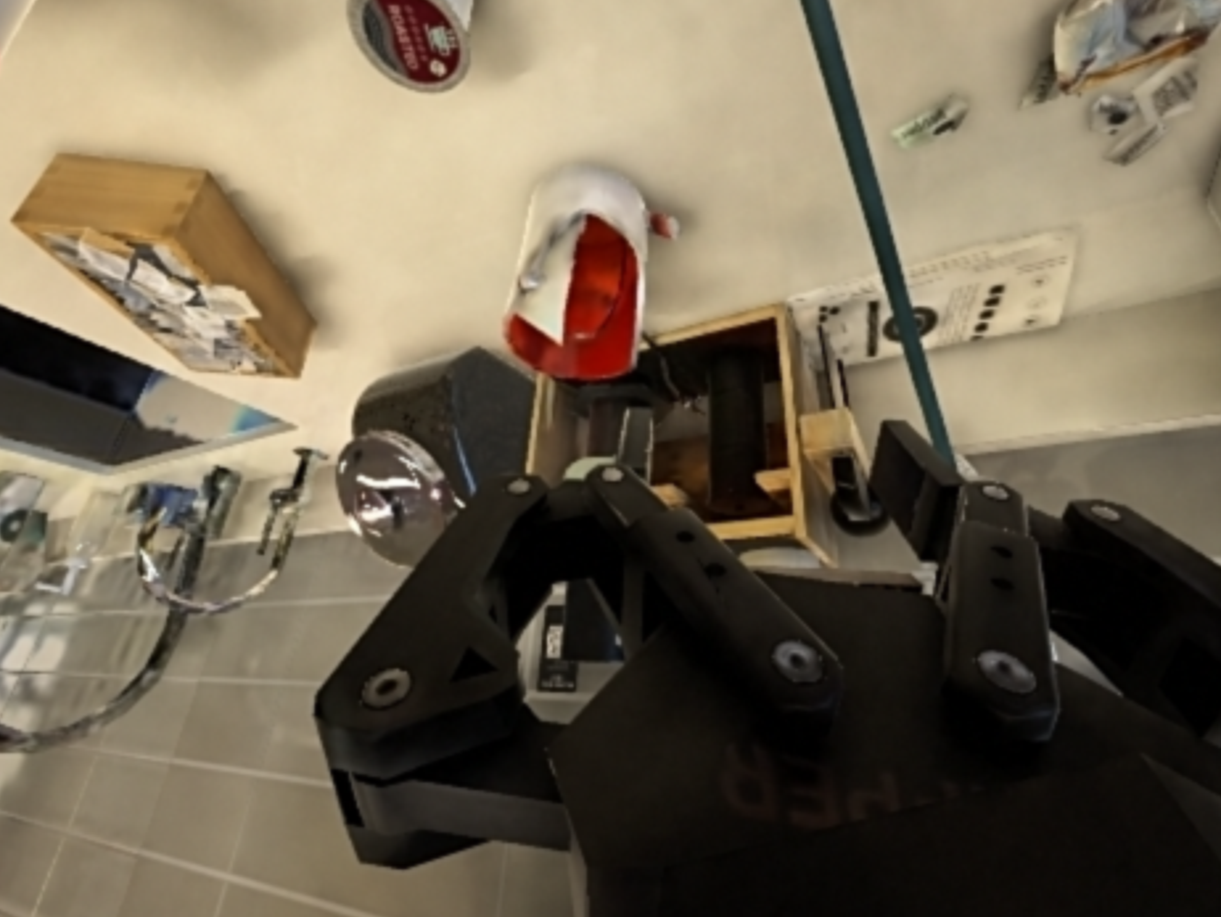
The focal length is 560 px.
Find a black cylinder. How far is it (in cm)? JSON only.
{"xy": [741, 368], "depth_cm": 50.6}
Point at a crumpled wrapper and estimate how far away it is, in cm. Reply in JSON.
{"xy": [1182, 17], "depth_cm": 23.9}
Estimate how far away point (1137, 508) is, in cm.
42.3
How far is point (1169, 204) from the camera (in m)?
0.367
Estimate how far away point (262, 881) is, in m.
0.639
